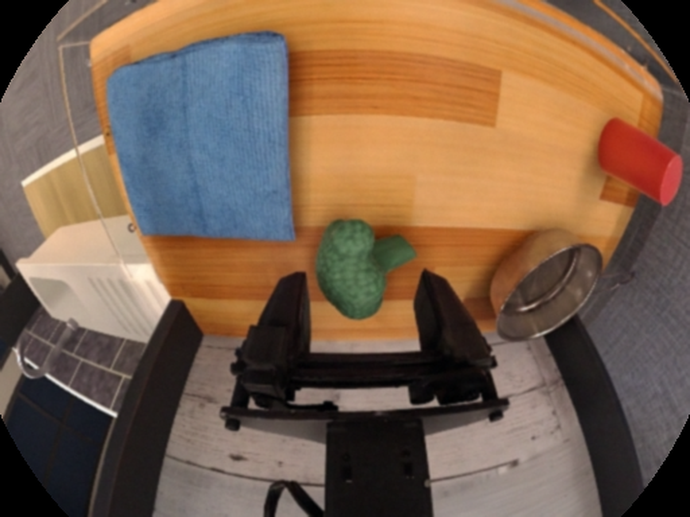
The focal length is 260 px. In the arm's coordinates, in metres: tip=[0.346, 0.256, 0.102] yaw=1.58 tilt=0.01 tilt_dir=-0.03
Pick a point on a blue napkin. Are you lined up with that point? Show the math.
Blue napkin: pixel (204, 136)
Going straight down, the gripper lands at: (360, 248)
Gap right in the picture ≈ -0.074 m
Gap up in the picture ≈ 0.069 m
Picture right, in the arm's axes = (cos(yaw), sin(yaw)) = (cos(1.58), sin(1.58)) = (-0.009, 1.000)
Picture up, in the arm's axes = (-sin(yaw), cos(yaw)) = (-1.000, -0.009)
Move = gap right × picture right + gap up × picture up = -0.074 × (-0.009, 1.000) + 0.069 × (-1.000, -0.009) = (-0.068, -0.075) m
Target = tip + move = (0.346, 0.256) + (-0.068, -0.075) = (0.278, 0.181) m
Distance to move = √((-0.068)² + (-0.075)²) = 0.101 m
Lined up (within 0.02 m)? 0.101 ≥ 0.02, so no
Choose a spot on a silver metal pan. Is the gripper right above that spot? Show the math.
Silver metal pan: pixel (543, 259)
Going straight down, the gripper lands at: (360, 248)
Gap right in the picture ≈ 0.105 m
Gap up in the picture ≈ 0.011 m, ignoring height (the point only appears below the landing spot because of the viewpoint)
Picture right, in the arm's axes = (cos(yaw), sin(yaw)) = (cos(1.58), sin(1.58)) = (-0.009, 1.000)
Picture up, in the arm's axes = (-sin(yaw), cos(yaw)) = (-1.000, -0.009)
Move = gap right × picture right + gap up × picture up = 0.105 × (-0.009, 1.000) + 0.011 × (-1.000, -0.009) = (-0.012, 0.105) m
Target = tip + move = (0.346, 0.256) + (-0.012, 0.105) = (0.334, 0.361) m
Distance to move = √((-0.012)² + 0.105²) = 0.106 m
Lined up (within 0.02 m)? 0.106 ≥ 0.02, so no
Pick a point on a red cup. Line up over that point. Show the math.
Red cup: pixel (617, 160)
Going straight down, the gripper lands at: (360, 248)
Gap right in the picture ≈ 0.155 m
Gap up in the picture ≈ 0.079 m
Picture right, in the arm's axes = (cos(yaw), sin(yaw)) = (cos(1.58), sin(1.58)) = (-0.009, 1.000)
Picture up, in the arm's axes = (-sin(yaw), cos(yaw)) = (-1.000, -0.009)
Move = gap right × picture right + gap up × picture up = 0.155 × (-0.009, 1.000) + 0.079 × (-1.000, -0.009) = (-0.080, 0.154) m
Target = tip + move = (0.346, 0.256) + (-0.080, 0.154) = (0.266, 0.410) m
Distance to move = √((-0.080)² + 0.154²) = 0.174 m
Lined up already (within 0.02 m)? 0.174 ≥ 0.02, so no
